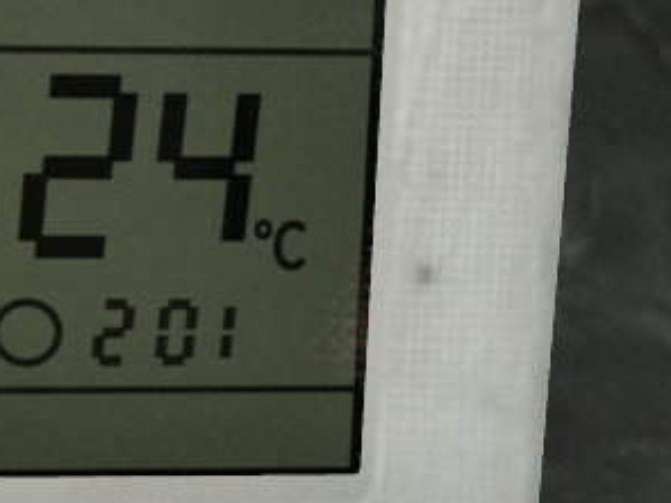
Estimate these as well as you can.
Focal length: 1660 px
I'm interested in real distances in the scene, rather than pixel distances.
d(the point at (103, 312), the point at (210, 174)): 0.3in
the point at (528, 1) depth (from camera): 3.1in
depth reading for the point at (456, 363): 3.2in
